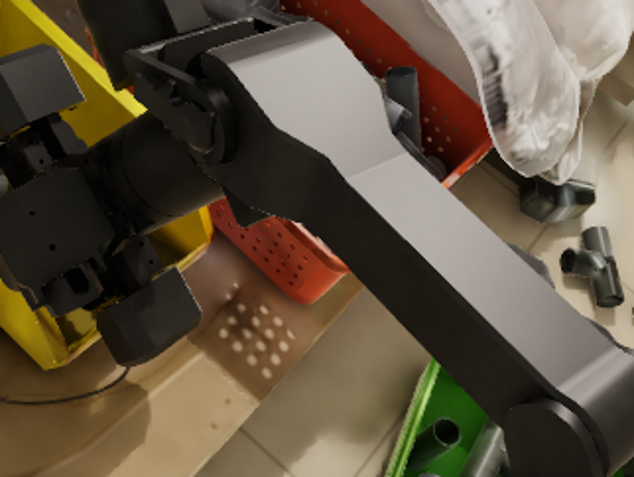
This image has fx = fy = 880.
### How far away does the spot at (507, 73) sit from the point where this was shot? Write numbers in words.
six hundred twenty-seven millimetres

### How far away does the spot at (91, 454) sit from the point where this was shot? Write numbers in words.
five hundred twenty-two millimetres

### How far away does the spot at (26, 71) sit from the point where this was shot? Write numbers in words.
four hundred eighty-three millimetres

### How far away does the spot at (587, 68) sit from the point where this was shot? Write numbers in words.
six hundred seventy-six millimetres

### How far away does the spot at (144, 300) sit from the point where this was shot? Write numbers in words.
four hundred ninety-eight millimetres

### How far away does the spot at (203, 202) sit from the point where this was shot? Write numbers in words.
four hundred forty-three millimetres

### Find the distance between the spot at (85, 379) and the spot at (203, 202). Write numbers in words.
one hundred seventy-four millimetres

